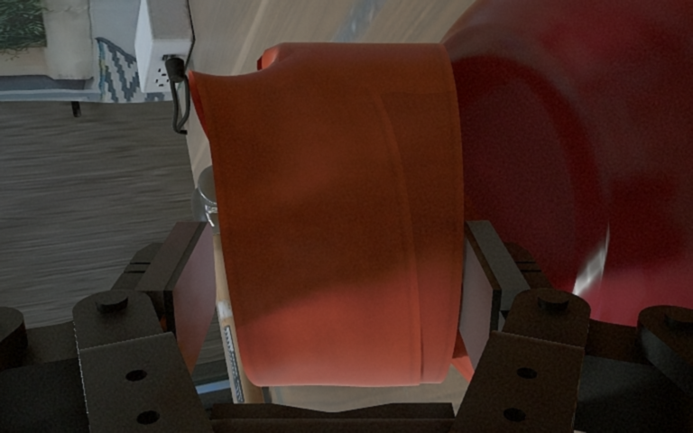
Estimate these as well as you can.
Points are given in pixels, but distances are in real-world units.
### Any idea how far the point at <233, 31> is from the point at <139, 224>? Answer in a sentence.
The straight-line distance between the point at <233, 31> and the point at <139, 224> is 152.1 centimeters.

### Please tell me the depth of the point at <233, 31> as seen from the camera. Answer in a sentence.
The depth of the point at <233, 31> is 62.2 centimeters.

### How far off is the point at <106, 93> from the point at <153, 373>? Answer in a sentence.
The direct distance between the point at <153, 373> and the point at <106, 93> works out to 105.2 centimeters.

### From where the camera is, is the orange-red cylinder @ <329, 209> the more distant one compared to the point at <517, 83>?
no

